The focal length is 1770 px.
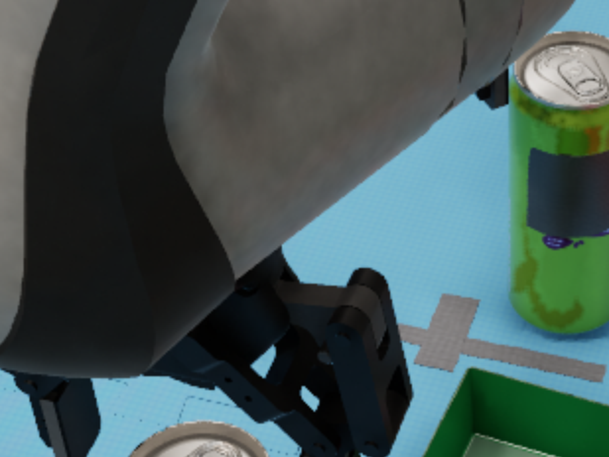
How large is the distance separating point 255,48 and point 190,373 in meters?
0.255

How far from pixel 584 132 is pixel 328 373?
237mm

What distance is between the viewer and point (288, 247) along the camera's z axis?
2.980 ft

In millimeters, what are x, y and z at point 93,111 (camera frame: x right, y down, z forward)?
(-33, -18, 281)

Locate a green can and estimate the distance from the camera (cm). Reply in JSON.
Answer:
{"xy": [546, 166], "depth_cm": 77.3}

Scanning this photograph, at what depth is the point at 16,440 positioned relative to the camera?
0.828 m

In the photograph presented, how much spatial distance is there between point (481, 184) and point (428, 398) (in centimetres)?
15.2

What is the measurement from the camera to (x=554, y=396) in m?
0.767

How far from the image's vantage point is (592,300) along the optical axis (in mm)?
827

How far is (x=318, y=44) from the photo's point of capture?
12.85 inches

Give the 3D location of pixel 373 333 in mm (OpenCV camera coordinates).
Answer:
(21, 31, 526)

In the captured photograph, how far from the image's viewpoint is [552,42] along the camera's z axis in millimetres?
787

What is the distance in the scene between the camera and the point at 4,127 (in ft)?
0.954

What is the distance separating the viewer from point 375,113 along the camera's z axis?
34.4 centimetres
